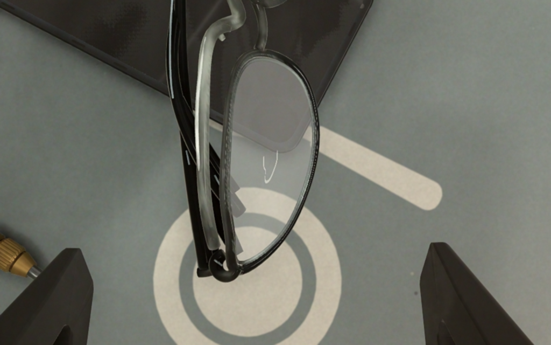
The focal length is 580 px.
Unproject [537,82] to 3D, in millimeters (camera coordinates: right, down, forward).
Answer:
(104, -35, 229)

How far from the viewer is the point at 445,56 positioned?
22.9 centimetres

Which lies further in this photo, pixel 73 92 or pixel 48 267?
pixel 73 92

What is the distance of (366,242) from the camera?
0.227 meters

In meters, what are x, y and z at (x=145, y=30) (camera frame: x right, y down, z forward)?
(-0.050, -0.054, 0.220)

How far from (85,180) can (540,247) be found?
18.1 centimetres

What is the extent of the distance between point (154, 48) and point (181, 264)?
0.084 metres

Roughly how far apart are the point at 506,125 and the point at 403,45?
0.168 ft

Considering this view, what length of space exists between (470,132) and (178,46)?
125 mm

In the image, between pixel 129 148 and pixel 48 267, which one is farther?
pixel 129 148

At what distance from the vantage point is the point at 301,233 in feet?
0.746

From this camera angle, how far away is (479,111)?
229 mm

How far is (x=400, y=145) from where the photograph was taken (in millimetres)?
228

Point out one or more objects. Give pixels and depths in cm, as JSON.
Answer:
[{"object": "black framed glasses", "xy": [247, 181], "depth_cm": 15.7}]

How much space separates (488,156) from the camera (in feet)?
0.749

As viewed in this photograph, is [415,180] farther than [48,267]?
Yes

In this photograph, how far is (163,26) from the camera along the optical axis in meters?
0.220

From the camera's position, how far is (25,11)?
0.220 m
